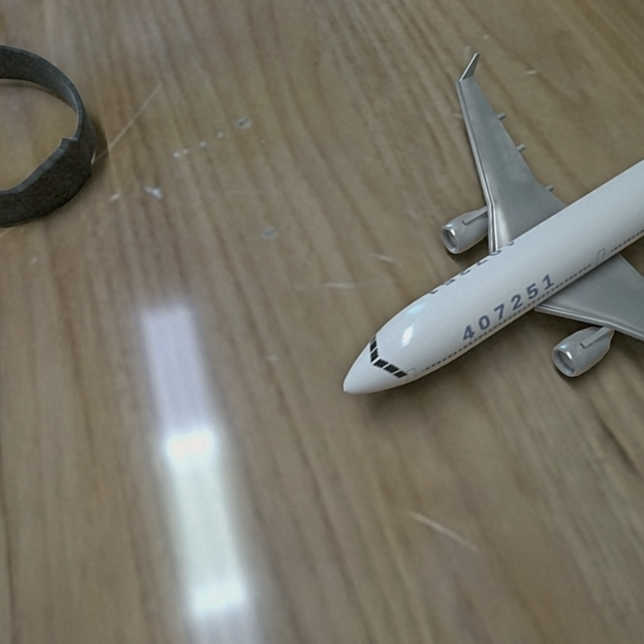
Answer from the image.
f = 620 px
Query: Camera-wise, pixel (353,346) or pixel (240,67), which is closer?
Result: Pixel (353,346)
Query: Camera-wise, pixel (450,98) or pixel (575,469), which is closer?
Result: Pixel (575,469)
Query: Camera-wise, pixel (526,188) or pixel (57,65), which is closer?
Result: Pixel (526,188)
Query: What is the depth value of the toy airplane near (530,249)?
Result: 14.8 centimeters
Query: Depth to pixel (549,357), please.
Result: 16.0 centimeters
